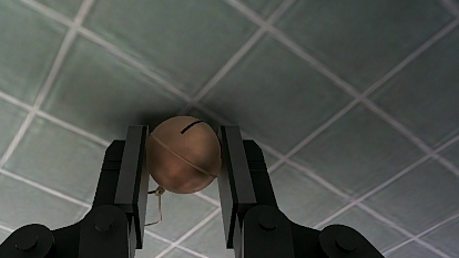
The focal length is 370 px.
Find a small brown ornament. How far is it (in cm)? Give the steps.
Location: (183, 147)
Endpoints: (148, 171), (218, 173)
Span in the image = √((218 − 148)² + (173 − 171)²) = 70 px
Real span ≈ 2.3 cm
Distance from the camera = focal length × real span / span in the image = 370 × 2.3 / 70 = 12.2 cm
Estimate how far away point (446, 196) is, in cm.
16.7
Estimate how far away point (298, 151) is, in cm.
15.0
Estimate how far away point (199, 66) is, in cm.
12.6
